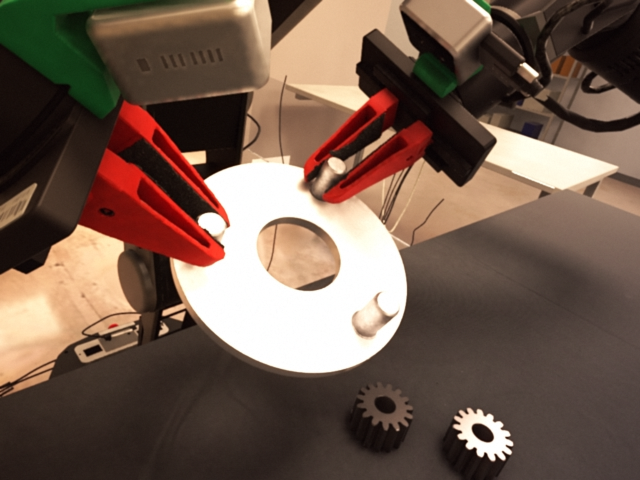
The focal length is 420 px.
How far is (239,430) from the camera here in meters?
0.293

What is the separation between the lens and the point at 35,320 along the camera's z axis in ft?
5.150

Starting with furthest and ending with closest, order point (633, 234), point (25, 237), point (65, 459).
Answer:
point (633, 234), point (65, 459), point (25, 237)

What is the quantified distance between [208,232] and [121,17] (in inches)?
4.01

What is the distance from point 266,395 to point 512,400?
21.1 cm

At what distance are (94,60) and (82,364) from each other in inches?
43.00

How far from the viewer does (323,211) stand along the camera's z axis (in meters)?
0.264

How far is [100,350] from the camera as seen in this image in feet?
3.481

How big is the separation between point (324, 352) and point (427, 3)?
17.6cm

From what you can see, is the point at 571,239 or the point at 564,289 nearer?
the point at 564,289

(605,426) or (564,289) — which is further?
(564,289)

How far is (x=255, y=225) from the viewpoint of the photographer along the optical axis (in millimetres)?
238

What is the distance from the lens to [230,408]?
1.007 feet

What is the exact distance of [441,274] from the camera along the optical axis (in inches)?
20.91

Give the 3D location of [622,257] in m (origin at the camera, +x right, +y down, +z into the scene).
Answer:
(0.489, 0.029, 0.682)

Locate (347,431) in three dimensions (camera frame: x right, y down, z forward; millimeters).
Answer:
(20, 140, 307)

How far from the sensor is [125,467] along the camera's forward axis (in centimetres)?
25.7

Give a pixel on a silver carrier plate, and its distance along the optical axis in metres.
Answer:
(232, 288), 0.209 metres
